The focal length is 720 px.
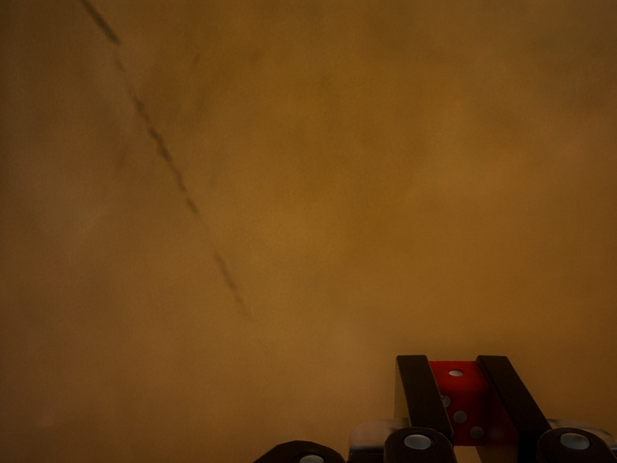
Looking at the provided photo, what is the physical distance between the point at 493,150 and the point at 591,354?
6.9cm

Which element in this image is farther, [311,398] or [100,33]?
[311,398]

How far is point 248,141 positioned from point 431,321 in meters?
0.076

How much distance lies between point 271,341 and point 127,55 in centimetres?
9.2

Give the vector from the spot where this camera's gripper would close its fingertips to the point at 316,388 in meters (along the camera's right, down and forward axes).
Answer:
(-0.030, 0.010, 0.053)

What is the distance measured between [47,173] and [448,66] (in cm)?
11.8

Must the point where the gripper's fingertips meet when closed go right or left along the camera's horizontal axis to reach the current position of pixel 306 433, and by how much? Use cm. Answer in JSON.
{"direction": "left", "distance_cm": 3.3}

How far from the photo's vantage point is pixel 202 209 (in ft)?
0.682

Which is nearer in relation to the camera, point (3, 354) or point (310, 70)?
point (310, 70)

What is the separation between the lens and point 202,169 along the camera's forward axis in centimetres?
20.5

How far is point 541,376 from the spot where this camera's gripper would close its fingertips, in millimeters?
63

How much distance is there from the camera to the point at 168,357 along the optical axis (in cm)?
21.8

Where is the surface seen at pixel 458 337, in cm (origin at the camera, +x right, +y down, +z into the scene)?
(4.5, 3.2, 21.5)

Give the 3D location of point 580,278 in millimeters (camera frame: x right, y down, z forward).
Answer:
(80, 14, 210)

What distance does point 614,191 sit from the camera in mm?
204

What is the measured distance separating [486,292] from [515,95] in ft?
0.188

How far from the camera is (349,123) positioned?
0.661 feet

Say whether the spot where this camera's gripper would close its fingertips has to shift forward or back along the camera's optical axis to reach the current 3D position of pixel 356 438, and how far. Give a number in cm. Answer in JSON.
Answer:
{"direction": "back", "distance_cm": 3.5}

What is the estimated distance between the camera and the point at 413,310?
0.214 meters

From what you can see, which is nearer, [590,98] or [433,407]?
[433,407]

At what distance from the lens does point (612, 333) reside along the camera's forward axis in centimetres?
21.4

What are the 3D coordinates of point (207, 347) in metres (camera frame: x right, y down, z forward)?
(-0.031, 0.035, 0.217)

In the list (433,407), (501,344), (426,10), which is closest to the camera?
(433,407)

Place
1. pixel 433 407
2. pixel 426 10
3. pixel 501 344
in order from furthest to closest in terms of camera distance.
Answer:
pixel 501 344 > pixel 426 10 > pixel 433 407

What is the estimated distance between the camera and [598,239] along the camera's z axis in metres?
0.208

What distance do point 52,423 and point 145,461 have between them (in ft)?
0.102

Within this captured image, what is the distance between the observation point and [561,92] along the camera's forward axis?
19.9 cm
